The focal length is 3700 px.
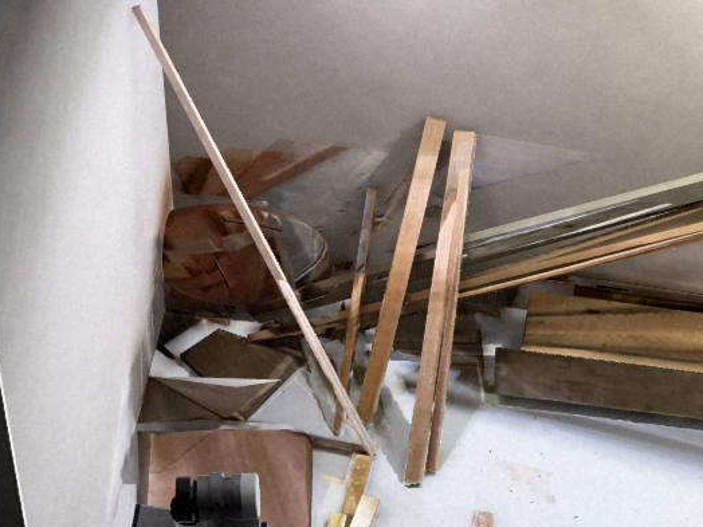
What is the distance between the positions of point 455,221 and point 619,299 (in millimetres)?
277

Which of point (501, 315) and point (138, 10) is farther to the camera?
point (501, 315)

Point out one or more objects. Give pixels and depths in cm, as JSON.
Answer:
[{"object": "long timber plank", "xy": [663, 385], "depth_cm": 458.4}, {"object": "leaning wood strip", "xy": [459, 140], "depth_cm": 442.3}, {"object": "thin leaning lath", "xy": [282, 279], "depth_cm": 441.3}]

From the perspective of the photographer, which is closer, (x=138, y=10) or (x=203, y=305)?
(x=138, y=10)

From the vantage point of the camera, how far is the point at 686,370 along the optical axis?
4.584 meters

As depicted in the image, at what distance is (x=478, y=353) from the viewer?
466.5 cm

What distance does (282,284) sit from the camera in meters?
4.418

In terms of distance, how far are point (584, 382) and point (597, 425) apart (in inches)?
2.24

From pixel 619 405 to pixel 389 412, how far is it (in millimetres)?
286

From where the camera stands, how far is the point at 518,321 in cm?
469.2

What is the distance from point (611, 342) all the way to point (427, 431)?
261 mm

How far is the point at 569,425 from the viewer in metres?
4.601

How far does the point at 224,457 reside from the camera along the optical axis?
4.554 m

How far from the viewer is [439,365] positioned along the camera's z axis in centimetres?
450.6

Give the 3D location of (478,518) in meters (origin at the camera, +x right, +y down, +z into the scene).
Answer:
(0.155, 0.312, 4.519)

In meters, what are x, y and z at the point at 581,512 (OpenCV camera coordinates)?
(0.282, 0.306, 4.529)

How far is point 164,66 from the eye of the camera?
4.232 meters
